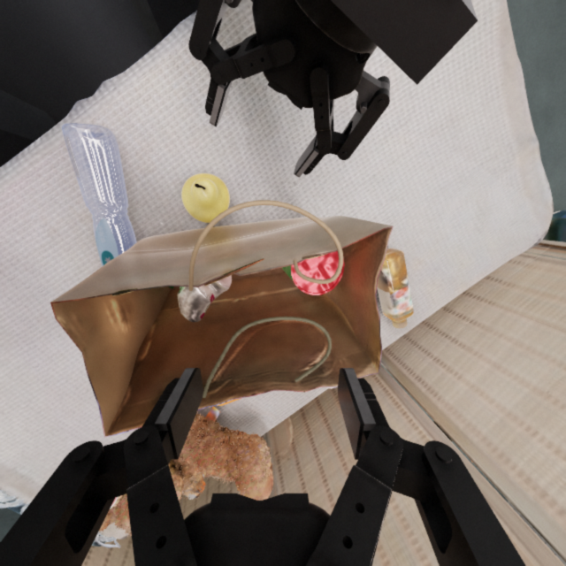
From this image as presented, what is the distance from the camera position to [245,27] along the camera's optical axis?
0.364 metres

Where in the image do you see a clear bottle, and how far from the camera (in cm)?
[105,176], 34.0 cm

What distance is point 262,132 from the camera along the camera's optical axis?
41.0 cm

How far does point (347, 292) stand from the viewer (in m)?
0.297

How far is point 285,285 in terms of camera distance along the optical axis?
0.438m

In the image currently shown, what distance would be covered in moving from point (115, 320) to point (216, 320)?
0.404 feet

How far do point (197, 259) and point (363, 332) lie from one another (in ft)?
0.657

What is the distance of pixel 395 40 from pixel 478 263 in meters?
0.641

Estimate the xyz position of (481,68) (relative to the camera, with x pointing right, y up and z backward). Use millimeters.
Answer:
(370, 400, -446)

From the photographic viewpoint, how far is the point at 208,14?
0.504ft

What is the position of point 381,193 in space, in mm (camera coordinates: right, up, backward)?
(198, 181, -481)

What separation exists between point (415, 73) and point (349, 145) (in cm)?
10.6

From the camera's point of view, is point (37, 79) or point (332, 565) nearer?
point (332, 565)

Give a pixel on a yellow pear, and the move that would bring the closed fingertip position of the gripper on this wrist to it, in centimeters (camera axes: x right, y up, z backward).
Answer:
(215, 198), offset (-9.4, 18.2, -21.7)

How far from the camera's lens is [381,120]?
44.1cm

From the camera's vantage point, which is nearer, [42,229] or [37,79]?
[42,229]

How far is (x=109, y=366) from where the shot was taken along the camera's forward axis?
230mm

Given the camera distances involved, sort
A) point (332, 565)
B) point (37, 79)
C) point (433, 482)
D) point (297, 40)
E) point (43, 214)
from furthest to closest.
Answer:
point (37, 79) > point (43, 214) > point (297, 40) > point (433, 482) > point (332, 565)

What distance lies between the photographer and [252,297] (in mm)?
403
